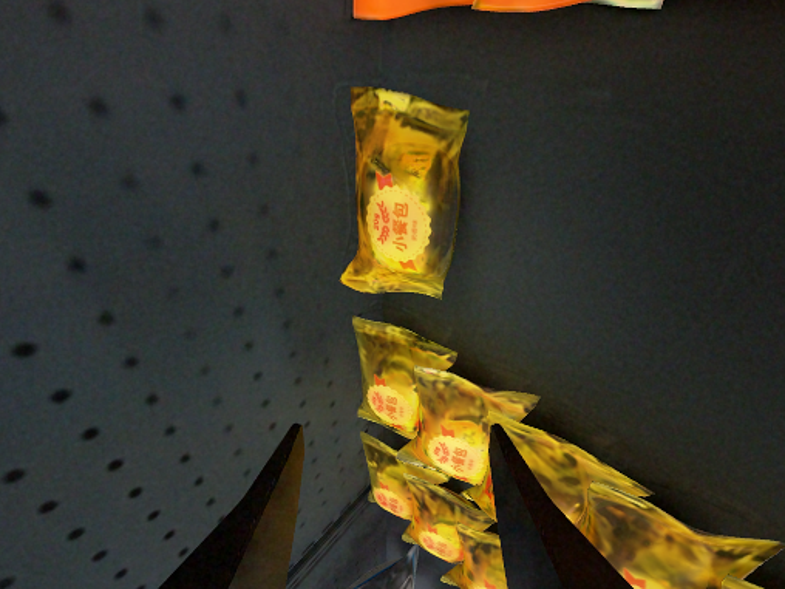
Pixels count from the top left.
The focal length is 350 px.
| the bun packet located at (450, 435) left or right of hand | Right |
| pixel (408, 583) horizontal side vs hand | Right |
| tool-frame up/down offset to pixel (391, 583) | 384 mm down |
| pixel (363, 586) left-right relation to gripper | Left |
| pixel (391, 583) offset left or right of the gripper | 6 mm to the left |
